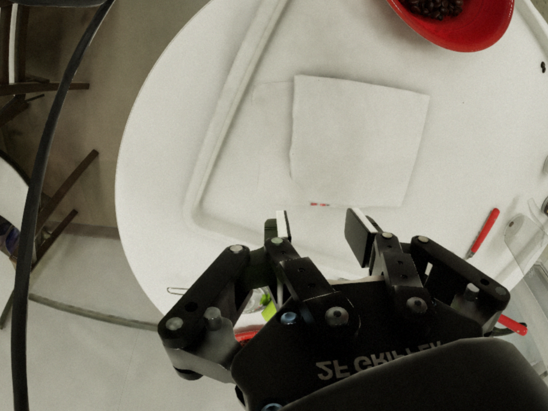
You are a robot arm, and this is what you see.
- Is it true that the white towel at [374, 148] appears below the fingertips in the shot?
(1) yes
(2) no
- (2)
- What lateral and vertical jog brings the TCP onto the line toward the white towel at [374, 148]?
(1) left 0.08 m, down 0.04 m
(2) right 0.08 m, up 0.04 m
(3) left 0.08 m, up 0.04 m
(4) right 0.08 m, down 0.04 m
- (2)
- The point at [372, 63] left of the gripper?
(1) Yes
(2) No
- (2)
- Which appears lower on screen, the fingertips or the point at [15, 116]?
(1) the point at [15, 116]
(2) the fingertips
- (2)
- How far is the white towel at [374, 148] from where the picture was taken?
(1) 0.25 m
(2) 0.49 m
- (1)
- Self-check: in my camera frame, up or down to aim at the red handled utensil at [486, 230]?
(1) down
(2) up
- (1)
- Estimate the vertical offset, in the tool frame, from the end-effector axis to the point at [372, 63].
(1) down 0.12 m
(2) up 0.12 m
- (2)
